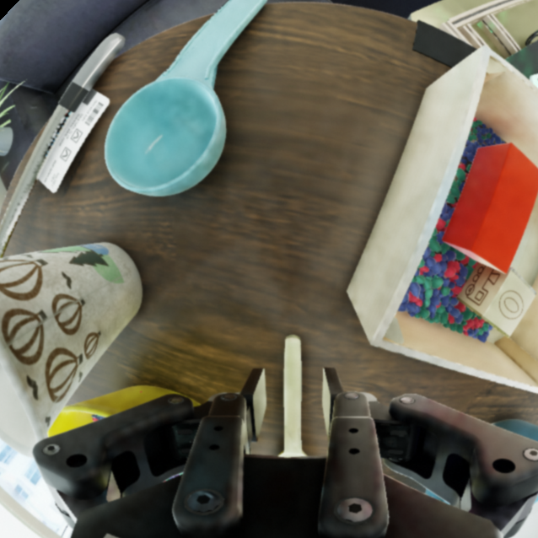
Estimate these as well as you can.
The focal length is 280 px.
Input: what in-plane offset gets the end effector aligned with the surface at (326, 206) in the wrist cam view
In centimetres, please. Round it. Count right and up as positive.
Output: [+2, +9]
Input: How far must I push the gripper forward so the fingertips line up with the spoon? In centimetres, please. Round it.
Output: 3
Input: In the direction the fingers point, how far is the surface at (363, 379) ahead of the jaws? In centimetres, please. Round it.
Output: 4
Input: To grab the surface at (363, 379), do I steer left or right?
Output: right
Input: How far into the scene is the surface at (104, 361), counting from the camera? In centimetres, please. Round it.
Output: 18
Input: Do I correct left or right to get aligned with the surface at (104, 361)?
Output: left
